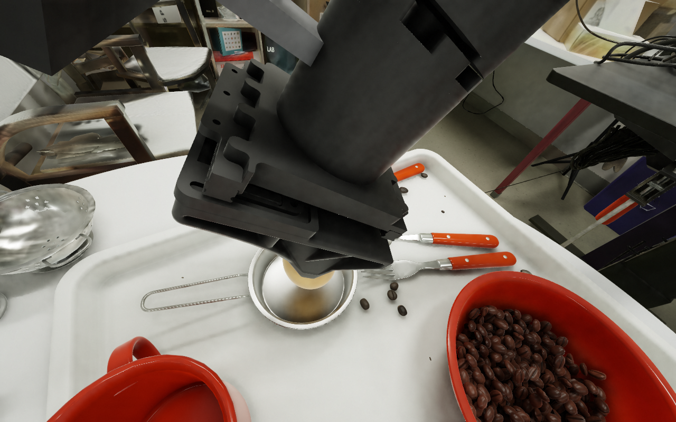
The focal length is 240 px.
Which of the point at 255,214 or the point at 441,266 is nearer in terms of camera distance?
the point at 255,214

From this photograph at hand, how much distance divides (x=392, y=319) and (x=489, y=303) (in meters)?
0.094

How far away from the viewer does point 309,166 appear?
87mm

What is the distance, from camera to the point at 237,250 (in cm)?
25.8

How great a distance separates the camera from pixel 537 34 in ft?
3.665

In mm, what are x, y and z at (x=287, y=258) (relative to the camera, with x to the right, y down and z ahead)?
(-29, 27, 136)

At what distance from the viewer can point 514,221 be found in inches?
11.78

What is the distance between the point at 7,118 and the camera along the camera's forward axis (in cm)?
56.5

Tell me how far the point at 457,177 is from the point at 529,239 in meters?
0.116

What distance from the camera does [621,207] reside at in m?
0.329

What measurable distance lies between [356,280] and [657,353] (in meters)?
0.287

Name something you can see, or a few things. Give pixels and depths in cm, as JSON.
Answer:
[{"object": "fork", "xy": [401, 271], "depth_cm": 26.1}, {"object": "steel colander", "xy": [16, 252], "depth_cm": 22.5}, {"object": "small steel pan", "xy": [314, 312], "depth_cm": 22.6}, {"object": "spoon", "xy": [475, 238], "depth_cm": 29.3}]

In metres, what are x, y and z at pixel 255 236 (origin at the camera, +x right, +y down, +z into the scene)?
(-0.036, 0.011, 0.104)

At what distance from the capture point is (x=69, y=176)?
2.282 ft

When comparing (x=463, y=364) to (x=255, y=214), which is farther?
(x=463, y=364)

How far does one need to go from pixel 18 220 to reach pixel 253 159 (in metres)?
0.333

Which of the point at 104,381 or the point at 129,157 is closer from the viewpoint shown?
the point at 104,381

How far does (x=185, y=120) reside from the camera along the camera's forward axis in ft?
3.036
